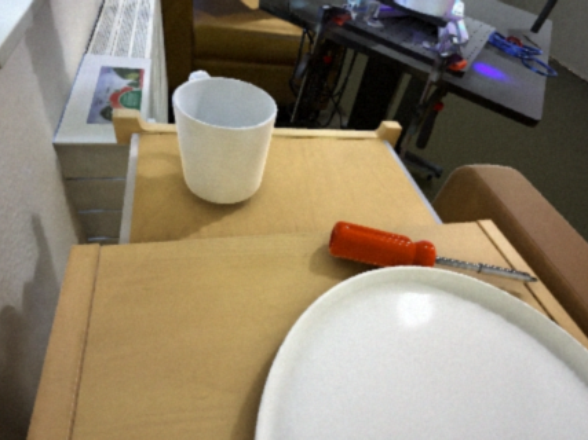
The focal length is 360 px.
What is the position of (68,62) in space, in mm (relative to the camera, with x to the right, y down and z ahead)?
(-384, -269, 627)

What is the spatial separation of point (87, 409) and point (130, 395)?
0.021 m

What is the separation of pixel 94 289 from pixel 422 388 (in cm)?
23.0

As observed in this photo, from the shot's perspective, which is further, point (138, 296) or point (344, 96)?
point (344, 96)

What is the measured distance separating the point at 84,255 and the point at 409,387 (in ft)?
0.798

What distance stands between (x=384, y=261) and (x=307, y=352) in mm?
101

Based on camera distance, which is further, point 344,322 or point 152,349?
point 344,322

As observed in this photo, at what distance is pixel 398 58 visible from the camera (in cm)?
66.5

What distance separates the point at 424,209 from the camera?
43.2 centimetres

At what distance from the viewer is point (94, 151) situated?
55.6cm

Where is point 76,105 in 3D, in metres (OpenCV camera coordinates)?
(-0.356, -0.189, 0.602)

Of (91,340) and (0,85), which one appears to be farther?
(0,85)

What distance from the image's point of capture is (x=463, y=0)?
1.176m

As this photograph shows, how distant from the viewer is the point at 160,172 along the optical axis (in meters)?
0.397

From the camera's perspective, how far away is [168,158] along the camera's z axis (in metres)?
0.415

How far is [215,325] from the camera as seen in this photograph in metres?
0.245

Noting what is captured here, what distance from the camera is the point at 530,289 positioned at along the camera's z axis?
0.316 meters
